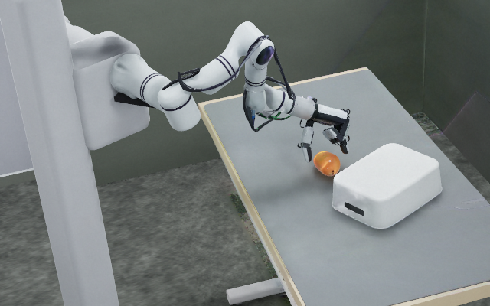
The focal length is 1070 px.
Query: Planning a pinch grasp on the white box: how wide is it?
Result: 0.29 metres.
Query: distance from the orange mango at (329, 160) to the white box at (408, 177)?
Result: 0.27 metres.
Query: Estimate the distance between the camera and the orange mango.
Result: 3.04 metres.
